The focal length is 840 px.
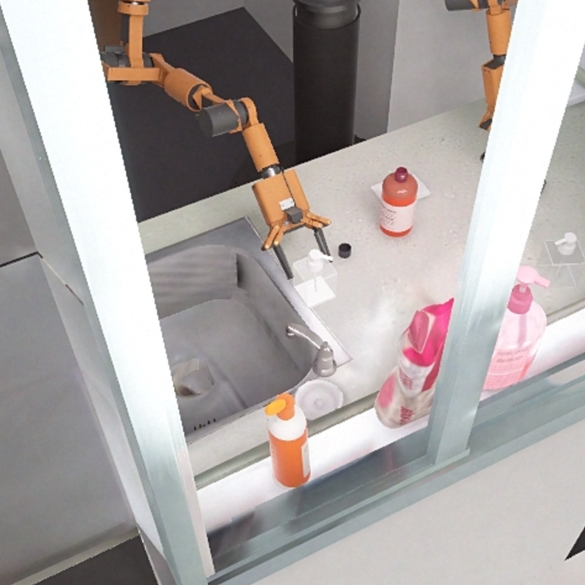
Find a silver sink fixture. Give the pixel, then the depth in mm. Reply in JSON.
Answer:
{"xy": [324, 365], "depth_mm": 1490}

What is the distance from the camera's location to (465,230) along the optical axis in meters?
1.729

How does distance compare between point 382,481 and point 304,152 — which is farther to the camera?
point 304,152

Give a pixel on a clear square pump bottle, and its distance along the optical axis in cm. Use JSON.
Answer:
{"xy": [324, 283], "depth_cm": 156.8}

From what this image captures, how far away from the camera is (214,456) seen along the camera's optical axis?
1407mm

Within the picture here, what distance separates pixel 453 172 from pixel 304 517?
3.027 feet

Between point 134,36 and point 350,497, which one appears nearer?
point 350,497

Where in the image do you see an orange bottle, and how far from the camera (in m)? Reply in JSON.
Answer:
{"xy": [403, 208], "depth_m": 1.651}

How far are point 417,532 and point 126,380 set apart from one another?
861mm

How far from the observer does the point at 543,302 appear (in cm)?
160.8

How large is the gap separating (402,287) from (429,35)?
3.741 feet

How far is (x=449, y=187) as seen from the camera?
5.941 feet

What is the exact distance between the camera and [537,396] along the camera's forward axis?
132.4 centimetres

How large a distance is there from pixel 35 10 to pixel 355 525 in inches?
37.74

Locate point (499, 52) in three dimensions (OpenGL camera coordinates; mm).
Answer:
(392, 456, -1619)

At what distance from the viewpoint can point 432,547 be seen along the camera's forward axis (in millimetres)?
1546

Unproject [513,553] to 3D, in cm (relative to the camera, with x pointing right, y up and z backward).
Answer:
(47.9, -56.6, -184.8)

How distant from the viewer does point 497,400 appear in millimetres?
1321

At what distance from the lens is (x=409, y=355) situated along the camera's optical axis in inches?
47.43

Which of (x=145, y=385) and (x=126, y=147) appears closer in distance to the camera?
(x=145, y=385)
